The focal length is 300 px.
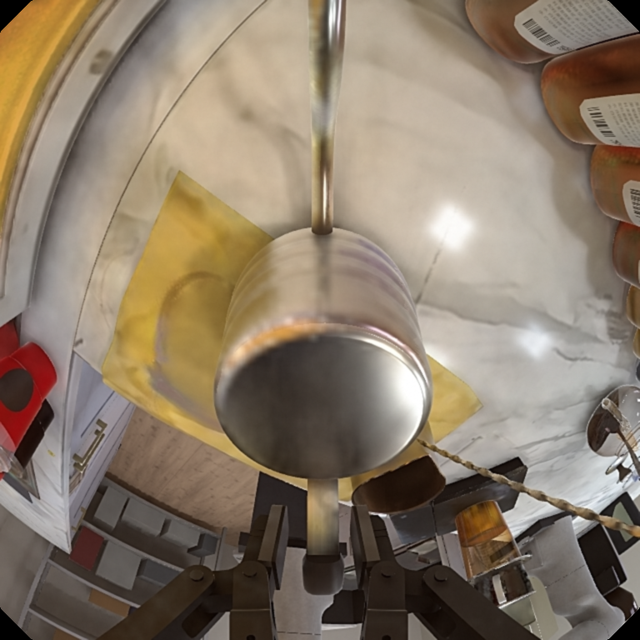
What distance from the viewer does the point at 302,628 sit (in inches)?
9.71

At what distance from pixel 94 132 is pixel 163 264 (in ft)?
0.38

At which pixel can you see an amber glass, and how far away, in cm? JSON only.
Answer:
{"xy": [493, 550], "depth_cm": 22.6}

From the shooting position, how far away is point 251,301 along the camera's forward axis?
0.386 ft

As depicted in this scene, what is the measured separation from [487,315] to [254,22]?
0.26 meters

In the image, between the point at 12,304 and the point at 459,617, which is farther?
the point at 12,304

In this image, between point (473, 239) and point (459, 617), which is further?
point (473, 239)

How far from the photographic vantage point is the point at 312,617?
269mm

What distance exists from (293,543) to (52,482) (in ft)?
1.69

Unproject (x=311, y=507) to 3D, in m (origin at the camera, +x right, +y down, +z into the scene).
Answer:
(-0.004, 0.089, 0.122)

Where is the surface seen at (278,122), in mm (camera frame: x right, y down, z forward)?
(-24, -115, 145)

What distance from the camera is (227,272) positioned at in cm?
18.6

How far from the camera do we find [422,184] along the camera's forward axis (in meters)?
0.16

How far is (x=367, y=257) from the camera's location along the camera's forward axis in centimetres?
13.6

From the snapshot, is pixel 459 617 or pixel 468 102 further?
pixel 468 102

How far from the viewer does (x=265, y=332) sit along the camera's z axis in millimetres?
92

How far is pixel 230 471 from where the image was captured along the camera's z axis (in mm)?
1586

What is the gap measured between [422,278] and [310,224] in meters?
0.08
